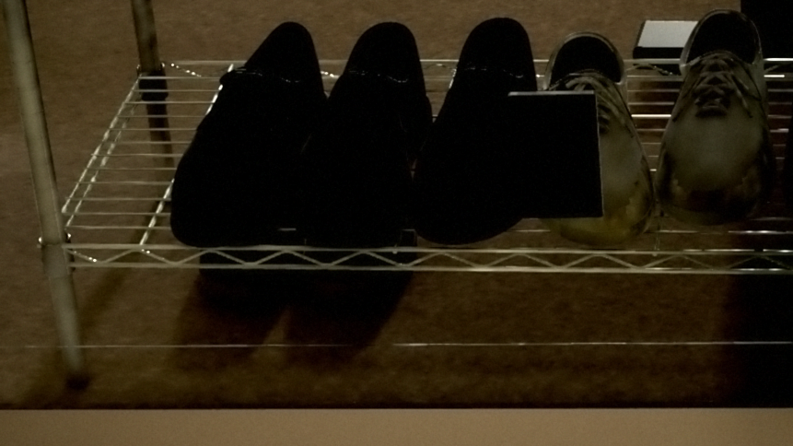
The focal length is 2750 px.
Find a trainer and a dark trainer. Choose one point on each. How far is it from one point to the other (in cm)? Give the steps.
Trainer: pixel (696, 189), depth ≈ 246.4 cm
Dark trainer: pixel (362, 202), depth ≈ 246.6 cm
Gap in the image plane ≈ 30.0 cm
Depth gap = 246.6 − 246.4 = 0.2 cm
Straight-line distance = √(gap in the image plane² + depth gap²) = √(30.0² + 0.2²) = 30.0 cm
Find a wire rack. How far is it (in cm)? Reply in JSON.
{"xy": [39, 154], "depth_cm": 250.3}
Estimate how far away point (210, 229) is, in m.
2.488
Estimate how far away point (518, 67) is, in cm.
269.6
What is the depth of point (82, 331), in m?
2.710
